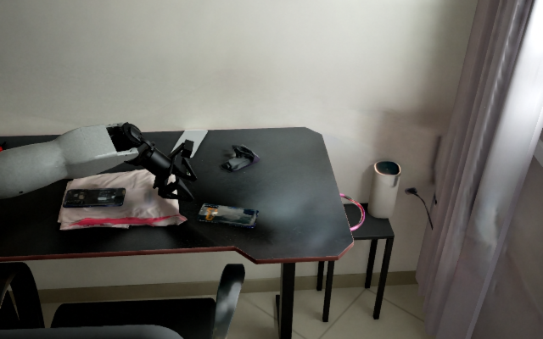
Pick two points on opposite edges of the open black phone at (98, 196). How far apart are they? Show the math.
True size ≈ 16.2 cm
Endpoints: (64, 198), (124, 196)
Apparent size = √((124 - 64)² + (198 - 196)²) = 60 px
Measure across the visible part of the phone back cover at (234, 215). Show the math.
True size ≈ 15.8 cm
Endpoints: (199, 211), (257, 219)
Apparent size = √((257 - 199)² + (219 - 211)²) = 59 px
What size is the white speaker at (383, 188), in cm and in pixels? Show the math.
True size ≈ 20.7 cm
Endpoints: (379, 217), (388, 161)
Apparent size = √((388 - 379)² + (217 - 161)²) = 57 px
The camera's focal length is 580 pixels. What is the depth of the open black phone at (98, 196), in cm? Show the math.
Depth = focal length · true size / apparent size = 580 · 16.2 / 60 = 156.6 cm
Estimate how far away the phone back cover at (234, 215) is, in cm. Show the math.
Depth = focal length · true size / apparent size = 580 · 15.8 / 59 = 155.3 cm
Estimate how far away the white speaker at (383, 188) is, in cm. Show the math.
Depth = focal length · true size / apparent size = 580 · 20.7 / 57 = 210.6 cm
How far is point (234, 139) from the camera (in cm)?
186.1
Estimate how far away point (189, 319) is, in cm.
166.5
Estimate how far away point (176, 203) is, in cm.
158.9
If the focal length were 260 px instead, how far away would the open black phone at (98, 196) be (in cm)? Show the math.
Depth = focal length · true size / apparent size = 260 · 16.2 / 60 = 70.2 cm
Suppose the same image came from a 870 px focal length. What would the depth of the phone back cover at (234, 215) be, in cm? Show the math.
Depth = focal length · true size / apparent size = 870 · 15.8 / 59 = 233.0 cm
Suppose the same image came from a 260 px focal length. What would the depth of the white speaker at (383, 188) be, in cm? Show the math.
Depth = focal length · true size / apparent size = 260 · 20.7 / 57 = 94.4 cm
